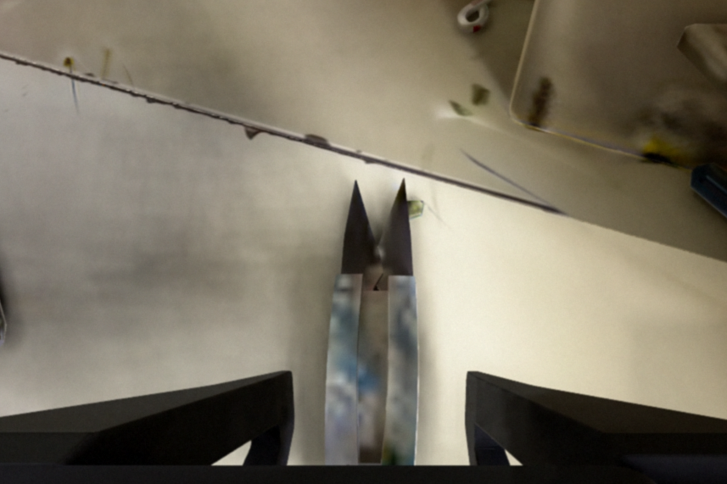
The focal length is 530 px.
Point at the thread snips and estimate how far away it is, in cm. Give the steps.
Position in the image: (364, 388)
Opposite edges: (330, 321), (418, 321)
Size in the image = 418 - 330 = 88 px
True size: about 2.4 cm
Depth = focal length * true size / size in the image = 530 * 2.4 / 88 = 14.5 cm
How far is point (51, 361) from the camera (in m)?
0.150
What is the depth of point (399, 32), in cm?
23.5
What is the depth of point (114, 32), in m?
0.235
